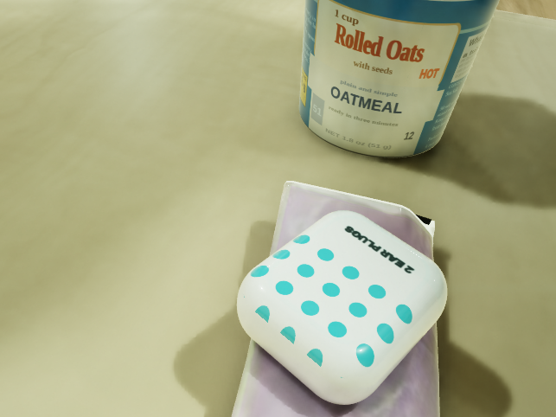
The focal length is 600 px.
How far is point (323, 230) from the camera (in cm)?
17.0
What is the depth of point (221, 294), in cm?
20.1
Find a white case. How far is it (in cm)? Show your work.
Location: (346, 267)
Edges: (281, 247), (405, 355)
Span in the image = sqrt((405 - 281)**2 + (355 - 247)**2) = 164 px
Physical span ~ 4.2 cm
Depth = focal length * physical span / span in the image = 600 * 4.2 / 164 = 15.4 cm
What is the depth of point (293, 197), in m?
0.210
